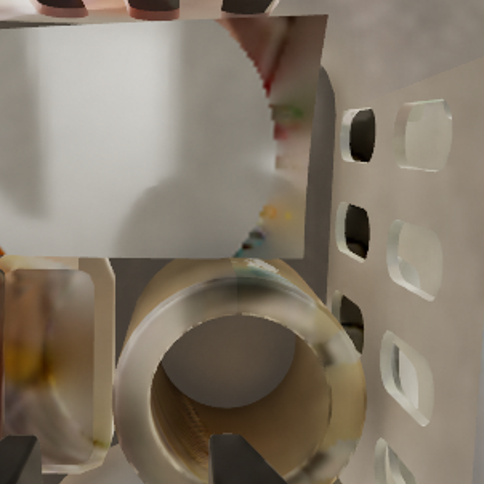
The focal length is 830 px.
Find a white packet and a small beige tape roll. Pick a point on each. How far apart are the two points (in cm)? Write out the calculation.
White packet: at (165, 122), depth ≈ 14.4 cm
Small beige tape roll: at (329, 398), depth ≈ 13.0 cm
Difference in the image plane ≈ 5.2 cm
Depth difference = 14.4 − 13.0 = 1.4 cm
Straight-line distance = √(difference in the image plane² + depth difference²) = √(5.2² + 1.4²) = 5.4 cm
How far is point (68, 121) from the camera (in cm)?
14.7
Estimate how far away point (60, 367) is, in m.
0.156
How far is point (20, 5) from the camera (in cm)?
14.8
